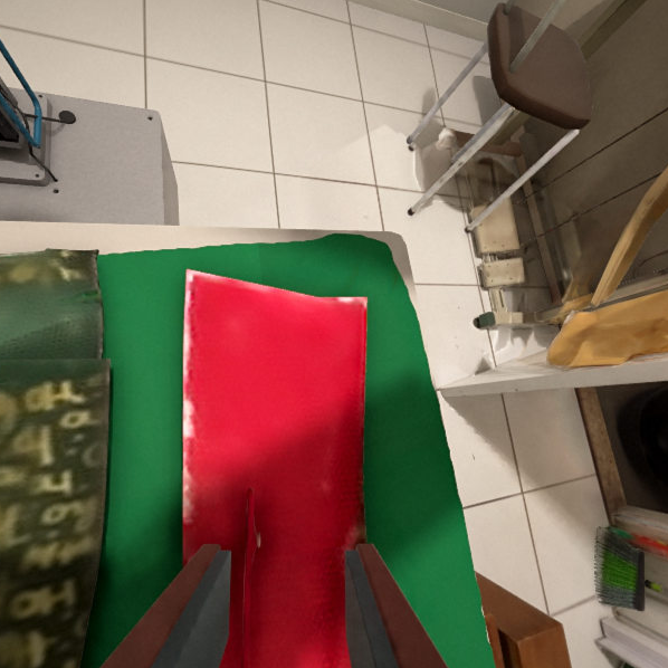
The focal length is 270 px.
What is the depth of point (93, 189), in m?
0.532
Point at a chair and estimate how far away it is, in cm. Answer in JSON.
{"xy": [530, 84], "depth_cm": 81.8}
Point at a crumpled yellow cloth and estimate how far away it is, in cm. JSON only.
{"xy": [624, 333], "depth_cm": 63.8}
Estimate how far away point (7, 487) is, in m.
0.077
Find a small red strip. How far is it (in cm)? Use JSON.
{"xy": [250, 528], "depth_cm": 8.1}
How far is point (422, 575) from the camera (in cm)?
11.0
